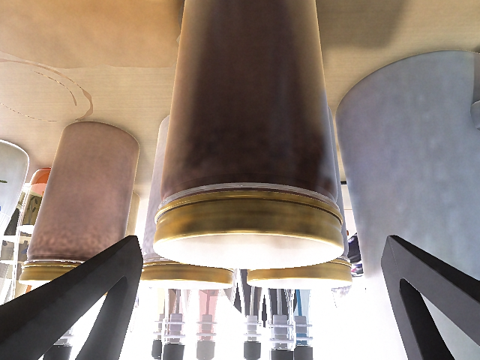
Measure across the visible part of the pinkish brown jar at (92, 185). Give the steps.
Actual size ≈ 15.2 cm
Endpoints: (70, 263), (110, 124)
Size in the image = √((110 - 70)² + (263 - 124)²) = 145 px
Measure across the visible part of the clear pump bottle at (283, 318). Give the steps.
Actual size ≈ 3.1 cm
Endpoints: (267, 319), (293, 318)
Size in the image = √((293 - 267)² + (319 - 318)²) = 26 px
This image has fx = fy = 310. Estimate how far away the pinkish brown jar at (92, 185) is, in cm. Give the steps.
Distance from the camera = focal length × actual size / size in the image = 310 × 15.2 / 145 = 32.5 cm
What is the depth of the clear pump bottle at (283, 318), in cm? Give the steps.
Distance from the camera = focal length × actual size / size in the image = 310 × 3.1 / 26 = 37.0 cm
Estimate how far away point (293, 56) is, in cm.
14.9
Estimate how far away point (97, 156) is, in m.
0.331
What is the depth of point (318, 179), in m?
0.129
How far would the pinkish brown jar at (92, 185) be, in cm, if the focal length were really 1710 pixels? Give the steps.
Distance from the camera = focal length × actual size / size in the image = 1710 × 15.2 / 145 = 179.3 cm
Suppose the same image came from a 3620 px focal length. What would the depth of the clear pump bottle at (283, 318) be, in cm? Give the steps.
Distance from the camera = focal length × actual size / size in the image = 3620 × 3.1 / 26 = 431.6 cm
